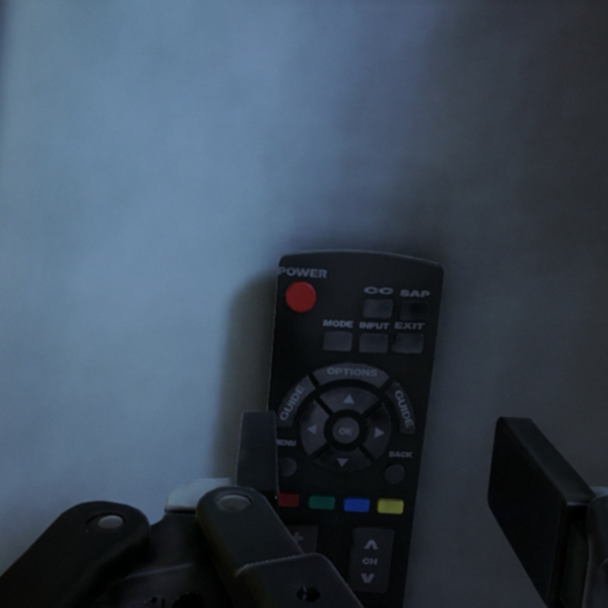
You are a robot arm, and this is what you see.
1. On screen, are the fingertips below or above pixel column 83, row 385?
below
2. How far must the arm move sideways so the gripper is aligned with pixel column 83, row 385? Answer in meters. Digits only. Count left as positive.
0.083
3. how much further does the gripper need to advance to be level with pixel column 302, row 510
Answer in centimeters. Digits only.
5.4
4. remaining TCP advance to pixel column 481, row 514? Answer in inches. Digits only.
3.1
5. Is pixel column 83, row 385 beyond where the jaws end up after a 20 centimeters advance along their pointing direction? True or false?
false
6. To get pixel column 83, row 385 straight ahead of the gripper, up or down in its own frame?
down
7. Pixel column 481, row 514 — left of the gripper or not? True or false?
false
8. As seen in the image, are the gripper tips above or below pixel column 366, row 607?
above
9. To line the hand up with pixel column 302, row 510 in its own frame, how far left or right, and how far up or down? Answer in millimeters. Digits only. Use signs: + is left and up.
[13, -43]
